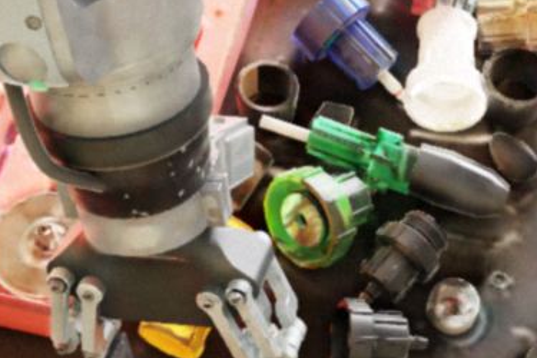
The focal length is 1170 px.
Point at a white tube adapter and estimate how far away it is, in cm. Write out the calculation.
Location: (450, 68)
Edges: (445, 7), (445, 131)
Span in pixels = 131 - 7 = 124 px
True span ≈ 8.2 cm
Distance = focal length · true span / span in pixels = 1170 · 8.2 / 124 = 77.4 cm
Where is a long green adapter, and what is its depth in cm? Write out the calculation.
Location: (334, 143)
Edges: (260, 119), (505, 201)
Span in pixels = √((505 - 260)² + (201 - 119)²) = 258 px
True span ≈ 16.2 cm
Distance = focal length · true span / span in pixels = 1170 · 16.2 / 258 = 73.5 cm
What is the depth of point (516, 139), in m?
0.77
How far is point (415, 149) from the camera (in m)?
0.74
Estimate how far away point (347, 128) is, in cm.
73.4
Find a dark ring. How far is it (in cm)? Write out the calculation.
Location: (272, 80)
Edges: (266, 60), (266, 134)
Span in pixels = 134 - 60 = 74 px
True span ≈ 4.8 cm
Distance = focal length · true span / span in pixels = 1170 · 4.8 / 74 = 75.9 cm
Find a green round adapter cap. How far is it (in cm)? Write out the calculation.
Location: (324, 206)
Edges: (270, 184), (353, 235)
Span in pixels = √((353 - 270)² + (235 - 184)²) = 97 px
True span ≈ 6.0 cm
Distance = focal length · true span / span in pixels = 1170 · 6.0 / 97 = 72.4 cm
